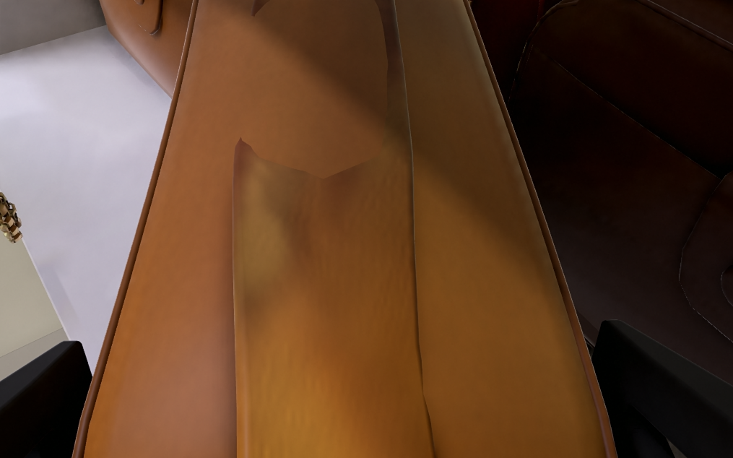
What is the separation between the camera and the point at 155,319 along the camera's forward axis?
0.090 meters

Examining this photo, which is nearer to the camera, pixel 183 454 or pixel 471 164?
pixel 183 454

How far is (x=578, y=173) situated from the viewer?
0.807ft

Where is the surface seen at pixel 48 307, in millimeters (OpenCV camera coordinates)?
(-622, 154, 1255)

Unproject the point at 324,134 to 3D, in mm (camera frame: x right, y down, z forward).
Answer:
(-7, -16, 109)

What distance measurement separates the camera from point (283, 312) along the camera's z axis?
81 millimetres

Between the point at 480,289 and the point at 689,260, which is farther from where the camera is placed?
the point at 689,260

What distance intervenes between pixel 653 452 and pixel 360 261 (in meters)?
0.056

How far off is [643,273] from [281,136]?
6.77 inches

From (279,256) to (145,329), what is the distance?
2.1 cm

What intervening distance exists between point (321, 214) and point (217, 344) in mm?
24

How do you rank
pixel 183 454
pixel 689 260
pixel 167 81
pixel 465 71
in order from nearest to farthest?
pixel 183 454 → pixel 465 71 → pixel 689 260 → pixel 167 81

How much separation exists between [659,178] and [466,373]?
158 mm

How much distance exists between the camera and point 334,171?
0.339 ft

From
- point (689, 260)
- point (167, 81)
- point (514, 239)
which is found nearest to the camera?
point (514, 239)

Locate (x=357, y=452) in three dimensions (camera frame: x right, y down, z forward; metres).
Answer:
(-0.001, 0.025, 0.072)

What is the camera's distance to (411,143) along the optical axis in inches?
4.32

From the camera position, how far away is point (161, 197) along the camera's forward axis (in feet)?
0.362

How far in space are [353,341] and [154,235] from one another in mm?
42

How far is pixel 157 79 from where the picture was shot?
408 mm

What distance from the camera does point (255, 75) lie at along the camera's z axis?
0.125 meters

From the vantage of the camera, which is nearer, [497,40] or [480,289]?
[480,289]

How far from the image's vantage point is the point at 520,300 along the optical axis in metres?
0.093
